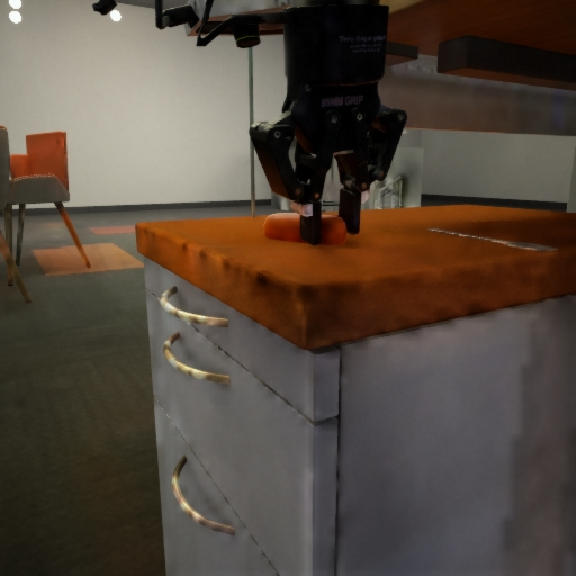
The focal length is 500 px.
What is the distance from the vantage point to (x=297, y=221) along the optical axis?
1.430 ft

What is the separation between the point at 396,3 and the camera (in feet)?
1.390

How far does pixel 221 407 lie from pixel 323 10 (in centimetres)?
31.7

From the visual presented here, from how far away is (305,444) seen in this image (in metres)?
0.308

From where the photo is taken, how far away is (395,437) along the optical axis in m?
0.334

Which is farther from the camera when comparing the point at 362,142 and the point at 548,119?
the point at 548,119

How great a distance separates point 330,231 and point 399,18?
20.4 centimetres

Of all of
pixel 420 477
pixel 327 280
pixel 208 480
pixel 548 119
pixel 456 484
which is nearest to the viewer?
pixel 327 280

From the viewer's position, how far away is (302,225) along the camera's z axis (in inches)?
16.53

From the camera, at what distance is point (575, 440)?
456 mm

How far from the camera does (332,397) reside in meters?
0.299

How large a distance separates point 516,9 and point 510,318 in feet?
0.862

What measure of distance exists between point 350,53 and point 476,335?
213 mm

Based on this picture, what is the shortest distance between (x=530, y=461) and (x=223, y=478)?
10.58 inches

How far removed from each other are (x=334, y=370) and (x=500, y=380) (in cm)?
16.0

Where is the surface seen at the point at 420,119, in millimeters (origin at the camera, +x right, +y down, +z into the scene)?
(173, -220, 651)

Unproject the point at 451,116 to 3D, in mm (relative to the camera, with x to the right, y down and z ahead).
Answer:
(223, -234, 679)

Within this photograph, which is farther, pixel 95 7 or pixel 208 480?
pixel 208 480

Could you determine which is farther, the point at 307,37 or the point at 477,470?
the point at 477,470

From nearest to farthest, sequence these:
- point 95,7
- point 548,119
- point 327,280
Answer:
point 327,280 → point 95,7 → point 548,119

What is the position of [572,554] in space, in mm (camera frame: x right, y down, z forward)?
(286, 268, 500)

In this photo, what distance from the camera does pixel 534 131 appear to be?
2.542 ft

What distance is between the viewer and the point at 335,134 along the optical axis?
14.65 inches
